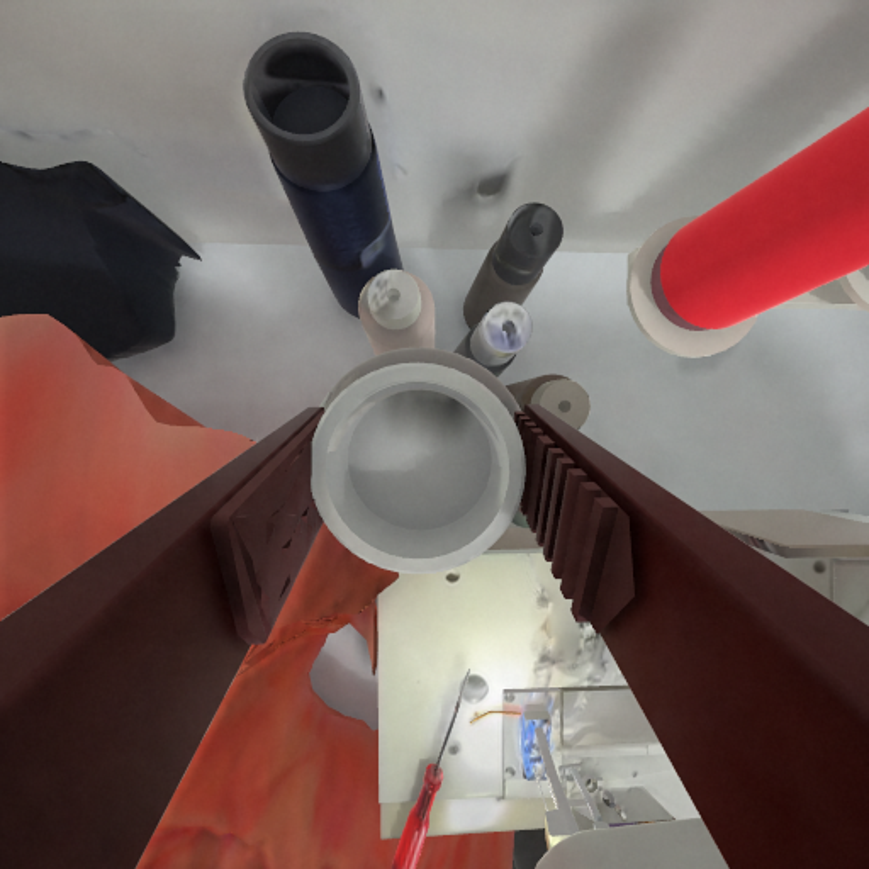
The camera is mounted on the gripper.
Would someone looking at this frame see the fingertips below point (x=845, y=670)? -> no
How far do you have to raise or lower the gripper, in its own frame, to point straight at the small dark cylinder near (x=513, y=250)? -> 65 millimetres up
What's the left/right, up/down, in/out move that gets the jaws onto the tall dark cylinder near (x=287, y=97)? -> 58 millimetres left, 120 millimetres up, 109 millimetres forward
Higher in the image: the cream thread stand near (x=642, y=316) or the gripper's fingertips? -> the cream thread stand near (x=642, y=316)
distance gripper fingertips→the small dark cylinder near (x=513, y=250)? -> 149 millimetres
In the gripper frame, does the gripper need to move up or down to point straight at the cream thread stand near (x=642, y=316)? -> up
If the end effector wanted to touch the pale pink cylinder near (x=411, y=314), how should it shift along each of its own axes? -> 7 millimetres left, 32 millimetres up, 109 millimetres forward
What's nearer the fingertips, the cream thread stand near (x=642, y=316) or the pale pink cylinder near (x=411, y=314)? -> the pale pink cylinder
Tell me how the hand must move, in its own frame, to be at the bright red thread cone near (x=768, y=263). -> 124 millimetres right, 49 millimetres up, 49 millimetres forward
